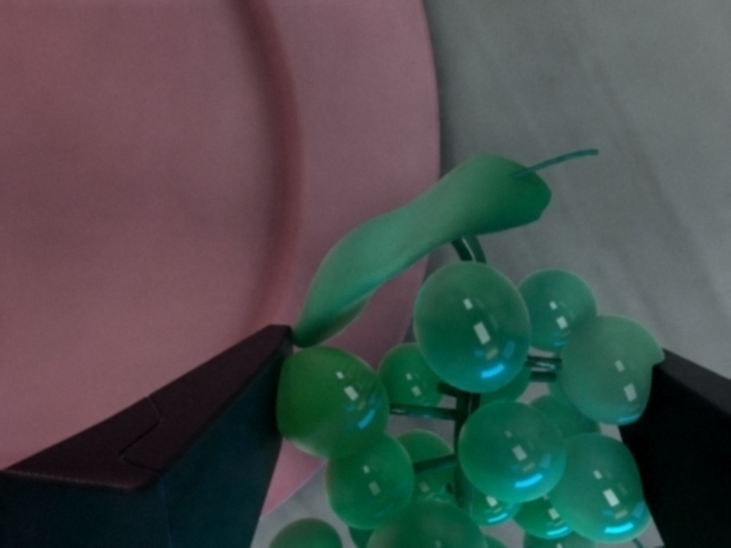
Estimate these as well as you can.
| estimated depth of pixel (61,99) | 144 millimeters |
| estimated depth of pixel (170,485) | 62 millimeters |
| greater camera distance (pixel (17,413), pixel (404,368)) | Pixel (17,413) |
| line length pixel (300,267) to pixel (183,65) | 53 millimeters |
| camera range to pixel (300,267) | 148 millimeters |
| farther item, pixel (704,467) vs pixel (183,65) | Pixel (183,65) |
